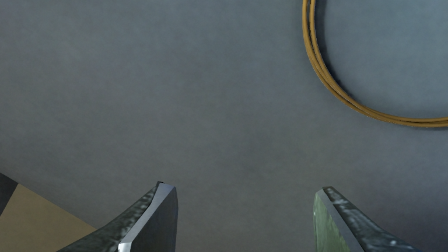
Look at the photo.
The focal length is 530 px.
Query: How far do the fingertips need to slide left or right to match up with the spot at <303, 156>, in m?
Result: In the left-right direction, the spot at <303, 156> is displaced from the claw by 0.034 meters to the right.
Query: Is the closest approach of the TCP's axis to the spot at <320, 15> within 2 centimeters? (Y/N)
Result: N.
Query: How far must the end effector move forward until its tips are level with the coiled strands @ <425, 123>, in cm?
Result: Along the tool axis, the coiled strands @ <425, 123> sits beyond the tool tip by 9.1 centimeters.
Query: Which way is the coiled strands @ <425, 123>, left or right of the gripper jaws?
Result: Relative to the end effector, the coiled strands @ <425, 123> falls on the right.
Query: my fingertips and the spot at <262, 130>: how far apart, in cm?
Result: The spot at <262, 130> lies roughly 12.9 centimeters from the fingertips.
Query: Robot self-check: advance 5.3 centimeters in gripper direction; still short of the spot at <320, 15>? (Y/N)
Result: Y.
